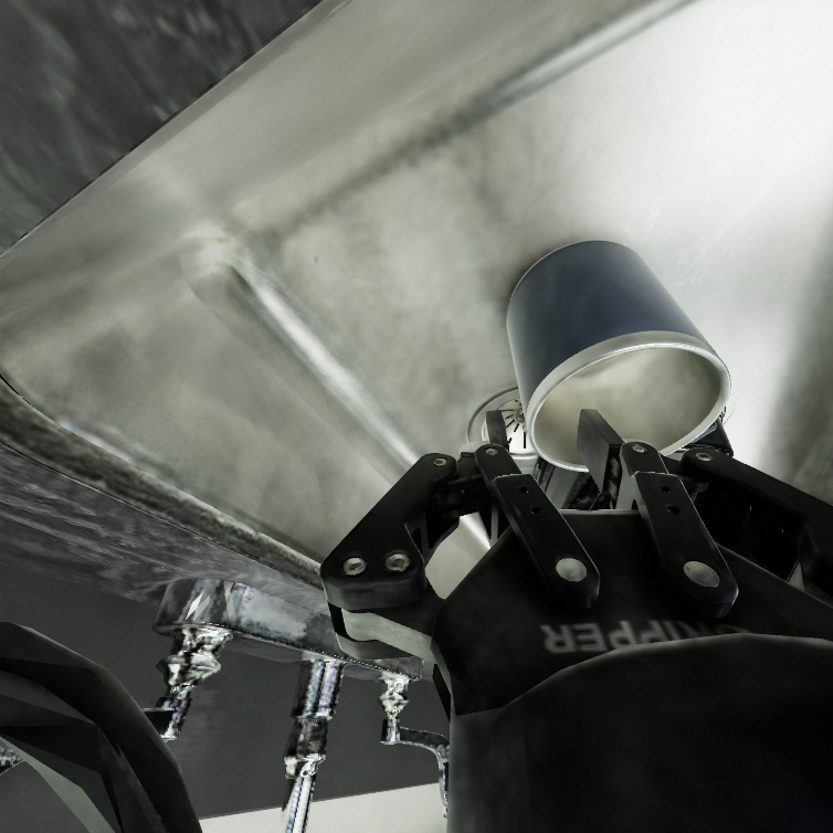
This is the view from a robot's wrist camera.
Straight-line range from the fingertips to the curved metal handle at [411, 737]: 33 centimeters.
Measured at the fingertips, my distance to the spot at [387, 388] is 15 centimeters.
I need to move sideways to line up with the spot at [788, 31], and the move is 9 centimeters right.
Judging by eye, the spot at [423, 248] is 20 centimeters from the camera.
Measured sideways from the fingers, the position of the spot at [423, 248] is 6 centimeters left.
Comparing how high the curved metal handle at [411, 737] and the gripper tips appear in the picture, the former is lower.
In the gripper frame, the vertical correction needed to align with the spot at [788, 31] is 16 centimeters up.
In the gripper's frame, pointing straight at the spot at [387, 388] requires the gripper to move down.
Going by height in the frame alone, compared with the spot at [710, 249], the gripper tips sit lower.
